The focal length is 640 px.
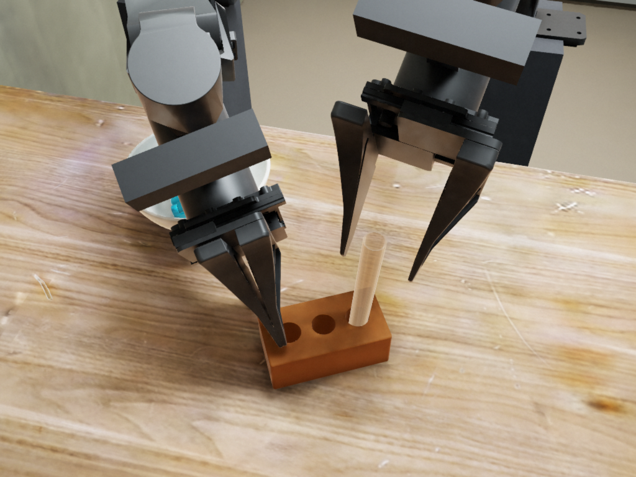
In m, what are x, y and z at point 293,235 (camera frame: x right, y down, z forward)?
(-0.024, -0.003, 0.631)

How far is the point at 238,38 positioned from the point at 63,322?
2.175ft

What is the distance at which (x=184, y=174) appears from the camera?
374 millimetres

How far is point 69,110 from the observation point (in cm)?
76.8

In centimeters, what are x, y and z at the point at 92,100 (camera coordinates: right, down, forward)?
(-27.7, -16.9, 78.0)

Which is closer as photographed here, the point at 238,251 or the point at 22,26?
the point at 238,251

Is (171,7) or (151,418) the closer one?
(171,7)

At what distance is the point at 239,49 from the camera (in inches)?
42.84

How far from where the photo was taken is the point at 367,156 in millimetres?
414

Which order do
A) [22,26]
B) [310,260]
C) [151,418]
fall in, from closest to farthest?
[151,418]
[310,260]
[22,26]

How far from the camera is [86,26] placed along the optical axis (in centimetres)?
160.0

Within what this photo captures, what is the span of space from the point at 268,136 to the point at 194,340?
27.8 centimetres

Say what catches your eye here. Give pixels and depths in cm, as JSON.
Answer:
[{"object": "clear test tube", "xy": [377, 240], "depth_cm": 43.5}]

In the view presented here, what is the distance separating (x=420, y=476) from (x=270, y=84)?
1.957 metres

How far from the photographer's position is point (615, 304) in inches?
22.54

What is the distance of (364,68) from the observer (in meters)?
2.328

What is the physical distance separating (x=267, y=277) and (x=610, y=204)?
397 mm

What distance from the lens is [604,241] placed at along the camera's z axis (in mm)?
622
